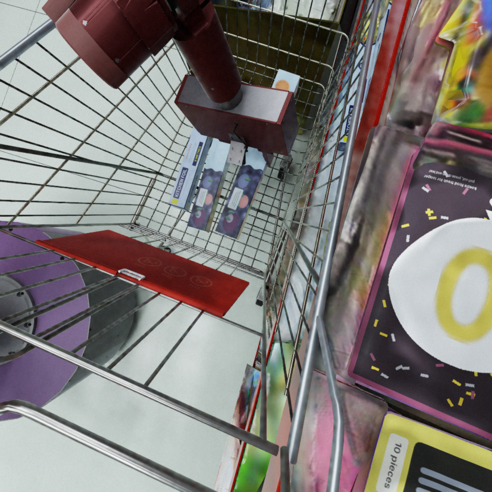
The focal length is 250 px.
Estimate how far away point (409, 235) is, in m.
0.195
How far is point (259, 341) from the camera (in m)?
0.847
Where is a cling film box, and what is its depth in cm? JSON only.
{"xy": [243, 188], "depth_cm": 46.6}
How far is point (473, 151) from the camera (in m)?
0.192
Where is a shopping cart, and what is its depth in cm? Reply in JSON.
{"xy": [185, 276], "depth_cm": 38.0}
